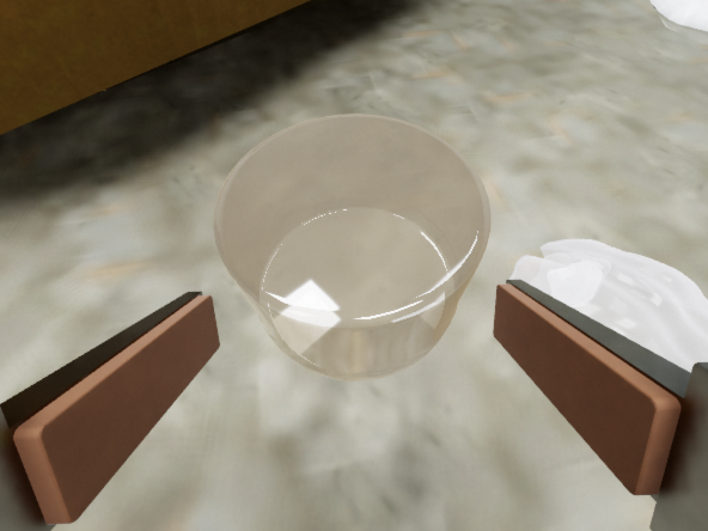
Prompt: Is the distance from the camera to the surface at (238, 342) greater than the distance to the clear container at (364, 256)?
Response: yes

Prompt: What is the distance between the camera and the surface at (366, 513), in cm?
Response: 11.0 cm

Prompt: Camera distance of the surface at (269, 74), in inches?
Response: 10.1 in

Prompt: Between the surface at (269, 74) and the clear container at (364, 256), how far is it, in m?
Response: 0.233 m

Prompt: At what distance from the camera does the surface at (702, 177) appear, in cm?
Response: 18.5 cm

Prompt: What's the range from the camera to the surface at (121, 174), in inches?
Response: 7.9 in

